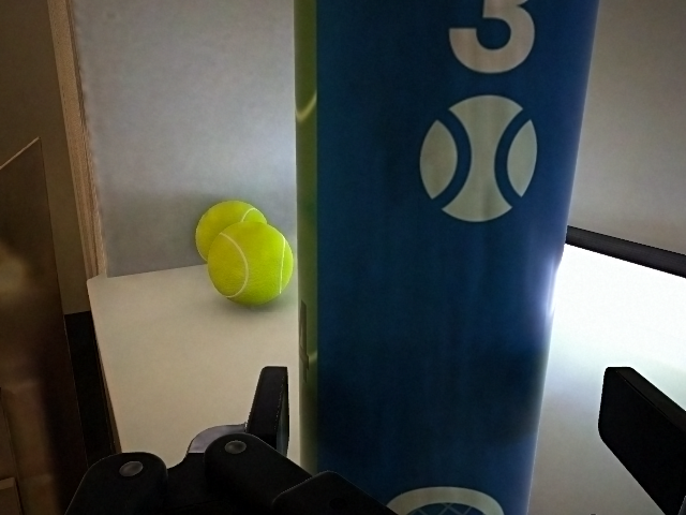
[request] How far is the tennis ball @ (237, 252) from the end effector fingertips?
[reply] 25.2 centimeters
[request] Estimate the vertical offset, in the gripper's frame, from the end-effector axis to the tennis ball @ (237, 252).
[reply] down: 1.5 centimeters
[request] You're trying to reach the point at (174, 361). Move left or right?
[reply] left
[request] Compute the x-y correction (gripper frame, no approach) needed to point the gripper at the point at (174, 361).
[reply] left: 12.8 centimeters / down: 6.7 centimeters
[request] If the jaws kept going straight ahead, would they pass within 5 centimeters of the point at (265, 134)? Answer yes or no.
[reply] no
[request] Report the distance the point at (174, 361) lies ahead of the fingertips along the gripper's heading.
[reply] 16.6 centimeters
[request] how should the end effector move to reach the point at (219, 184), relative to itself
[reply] left: 13.2 centimeters / up: 2.0 centimeters / forward: 35.4 centimeters
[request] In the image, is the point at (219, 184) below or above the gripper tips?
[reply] above
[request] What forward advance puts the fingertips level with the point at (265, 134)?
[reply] 37.2 centimeters
